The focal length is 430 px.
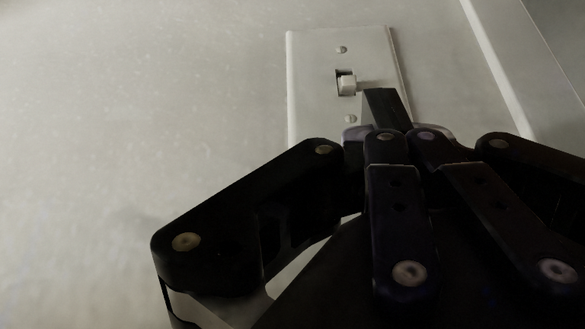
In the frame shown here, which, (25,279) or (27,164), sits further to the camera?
(27,164)

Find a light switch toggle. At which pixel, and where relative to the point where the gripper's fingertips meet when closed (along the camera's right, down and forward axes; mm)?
[350, 84], offset (-1, -25, 75)

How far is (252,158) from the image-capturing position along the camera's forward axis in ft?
0.770

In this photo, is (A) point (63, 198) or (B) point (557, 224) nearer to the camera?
(B) point (557, 224)

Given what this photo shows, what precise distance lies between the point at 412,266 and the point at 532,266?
0.020 meters

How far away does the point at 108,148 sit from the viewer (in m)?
0.244

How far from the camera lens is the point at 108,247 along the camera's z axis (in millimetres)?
206

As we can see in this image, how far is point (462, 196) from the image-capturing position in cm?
9.3

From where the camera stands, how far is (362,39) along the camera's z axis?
0.282 m

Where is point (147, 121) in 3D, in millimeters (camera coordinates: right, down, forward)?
(-86, -25, 256)

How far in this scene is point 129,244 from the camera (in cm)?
20.6

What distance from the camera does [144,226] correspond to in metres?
0.212

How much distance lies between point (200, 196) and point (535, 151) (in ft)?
0.509

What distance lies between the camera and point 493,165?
116 mm

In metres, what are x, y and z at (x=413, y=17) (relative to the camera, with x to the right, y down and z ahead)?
(0.085, -0.103, 0.303)

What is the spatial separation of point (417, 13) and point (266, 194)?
0.826 feet

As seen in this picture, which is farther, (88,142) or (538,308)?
(88,142)

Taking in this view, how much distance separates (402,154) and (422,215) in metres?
0.031
